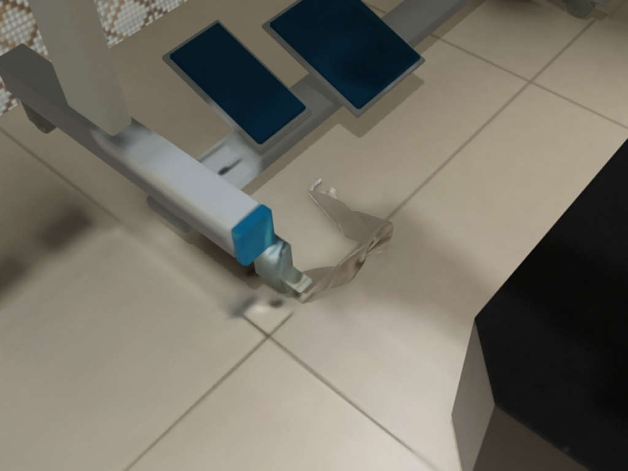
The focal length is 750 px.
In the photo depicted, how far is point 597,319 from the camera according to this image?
68.4 cm

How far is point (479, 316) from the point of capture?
2.267 ft

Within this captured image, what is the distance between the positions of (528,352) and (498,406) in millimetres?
60

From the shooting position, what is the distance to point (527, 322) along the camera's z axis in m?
0.69

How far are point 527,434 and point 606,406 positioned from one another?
70 millimetres

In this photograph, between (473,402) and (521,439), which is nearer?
(521,439)

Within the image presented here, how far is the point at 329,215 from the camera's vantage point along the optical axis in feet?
3.50

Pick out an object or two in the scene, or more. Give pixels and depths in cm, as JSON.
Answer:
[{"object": "taupe fabric", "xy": [333, 276], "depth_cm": 95.7}]

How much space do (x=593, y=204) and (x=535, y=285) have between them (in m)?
0.12

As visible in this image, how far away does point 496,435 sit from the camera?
0.67 m

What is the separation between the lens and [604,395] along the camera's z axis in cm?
63.8

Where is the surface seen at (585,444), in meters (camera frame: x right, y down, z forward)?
(0.221, 0.171, 0.612)

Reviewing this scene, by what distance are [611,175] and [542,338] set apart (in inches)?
8.79

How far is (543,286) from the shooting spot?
709 millimetres

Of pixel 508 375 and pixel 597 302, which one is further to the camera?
pixel 597 302

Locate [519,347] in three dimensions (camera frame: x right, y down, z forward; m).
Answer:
(0.183, 0.100, 0.669)

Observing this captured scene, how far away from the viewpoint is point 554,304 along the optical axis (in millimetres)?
696
